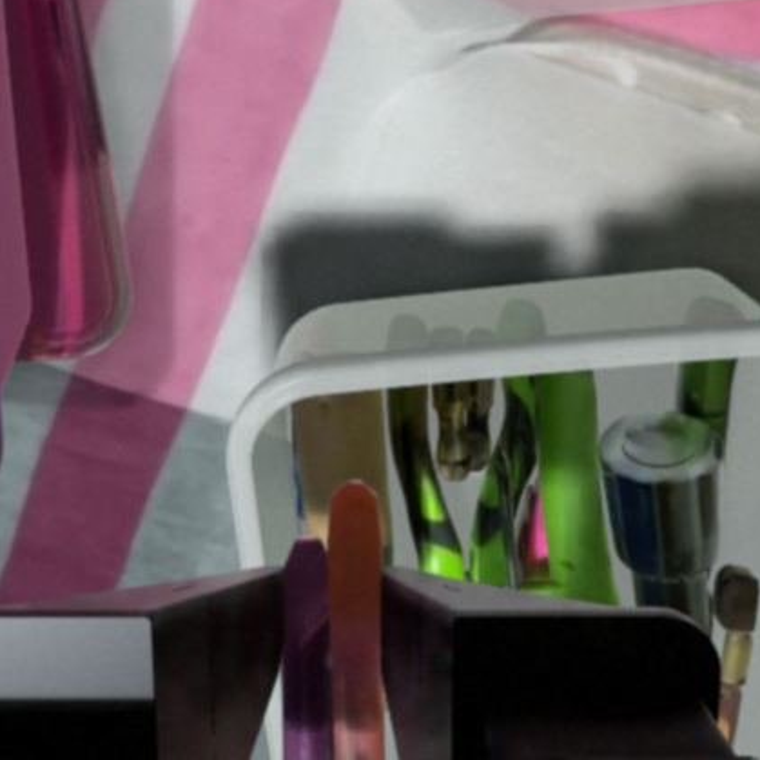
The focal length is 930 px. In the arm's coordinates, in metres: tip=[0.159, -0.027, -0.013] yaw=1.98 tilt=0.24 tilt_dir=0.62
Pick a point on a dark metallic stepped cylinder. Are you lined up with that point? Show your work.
Dark metallic stepped cylinder: pixel (637, 457)
Where the gripper would land: (338, 427)
Gap right in the picture ≈ 0.082 m
Gap up in the picture ≈ -0.021 m
Picture right, in the arm's axes = (cos(yaw), sin(yaw)) = (cos(1.98), sin(1.98)) = (-0.398, 0.917)
Picture up, in the arm's axes = (-sin(yaw), cos(yaw)) = (-0.917, -0.398)
Move = gap right * picture right + gap up * picture up = 0.082 * (-0.398, 0.917) + (-0.021) * (-0.917, -0.398) = (-0.013, 0.084) m
Target = tip + move = (0.159, -0.027) + (-0.013, 0.084) = (0.146, 0.057) m
Distance to move = sqrt((-0.013)^2 + 0.084^2) = 0.085 m
Lined up (within 0.02 m)? 0.085 >= 0.02, so no
